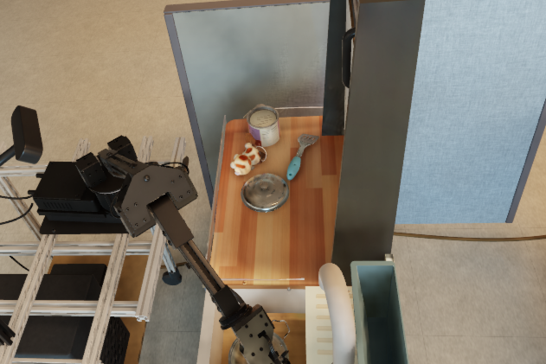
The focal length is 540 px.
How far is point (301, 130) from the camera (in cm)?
110.4
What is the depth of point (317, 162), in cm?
103.8
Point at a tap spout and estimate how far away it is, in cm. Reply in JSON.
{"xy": [343, 309], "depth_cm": 60.0}
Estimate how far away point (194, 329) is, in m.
1.383
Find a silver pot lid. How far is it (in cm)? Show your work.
Pixel: (265, 193)
Edges: (240, 192), (288, 192)
Size in pixels = 288 - 240 = 48 px
True size ~ 9.0 cm
Distance from the camera = focal length * true size / size in pixels = 540 * 9.0 / 48 = 101.2 cm
